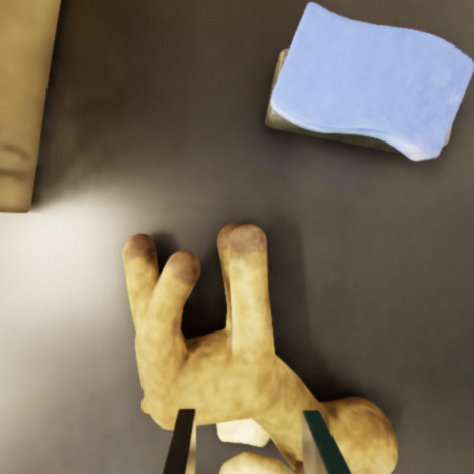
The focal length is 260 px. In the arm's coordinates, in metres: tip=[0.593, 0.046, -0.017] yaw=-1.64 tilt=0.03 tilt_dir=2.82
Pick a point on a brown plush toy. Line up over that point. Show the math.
Brown plush toy: pixel (193, 374)
Where the gripper would land: (240, 361)
Error right in the image: about -0.027 m
Error up in the image: about -0.010 m
Image right, in the arm's axes = (cos(yaw), sin(yaw)) = (cos(-1.64), sin(-1.64)) = (-0.069, -0.998)
Image up, in the arm's axes = (-sin(yaw), cos(yaw)) = (0.998, -0.069)
Move = error right * image right + error up * image up = -0.027 * (-0.069, -0.998) + (-0.010) * (0.998, -0.069) = (-0.008, 0.028) m
Goal = tip + move = (0.593, 0.046) + (-0.008, 0.028) = (0.585, 0.074) m
Length of the move = sqrt((-0.008)^2 + 0.028^2) = 0.029 m
Already lined up (within 0.02 m)? 0.029 >= 0.02, so no
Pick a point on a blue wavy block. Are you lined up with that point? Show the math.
Blue wavy block: pixel (353, 93)
Where the gripper would land: (240, 361)
Error right in the image: about 0.070 m
Error up in the image: about 0.160 m
Image right, in the arm's axes = (cos(yaw), sin(yaw)) = (cos(-1.64), sin(-1.64)) = (-0.069, -0.998)
Image up, in the arm's axes = (-sin(yaw), cos(yaw)) = (0.998, -0.069)
Move = error right * image right + error up * image up = 0.070 * (-0.069, -0.998) + 0.160 * (0.998, -0.069) = (0.155, -0.081) m
Goal = tip + move = (0.593, 0.046) + (0.155, -0.081) = (0.748, -0.035) m
Length of the move = sqrt(0.155^2 + (-0.081)^2) = 0.175 m
Lined up (within 0.02 m)? 0.175 >= 0.02, so no
